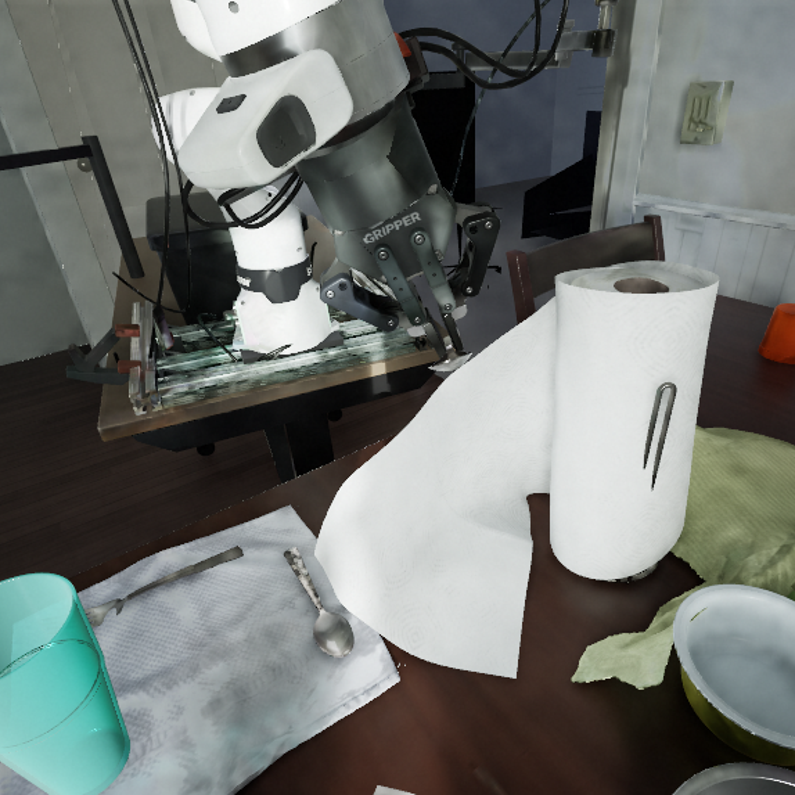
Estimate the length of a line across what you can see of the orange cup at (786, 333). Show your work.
Real size ≈ 10.3 cm
Endpoints: (781, 362), (793, 303)
Size in the image = √((793 - 781)² + (362 - 303)²) = 60 px
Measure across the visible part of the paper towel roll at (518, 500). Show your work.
Real size ≈ 37.6 cm
Endpoints: (378, 632), (711, 320)
Size in the image = √((711 - 378)² + (632 - 320)²) = 456 px
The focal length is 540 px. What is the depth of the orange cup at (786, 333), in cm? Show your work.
Depth = focal length × real size / size in the image = 540 × 10.3 / 60 = 92.7 cm
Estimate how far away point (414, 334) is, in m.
0.40
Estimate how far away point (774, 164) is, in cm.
106.3
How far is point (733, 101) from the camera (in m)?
1.08
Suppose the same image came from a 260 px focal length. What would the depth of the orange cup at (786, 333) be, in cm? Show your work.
Depth = focal length × real size / size in the image = 260 × 10.3 / 60 = 44.6 cm
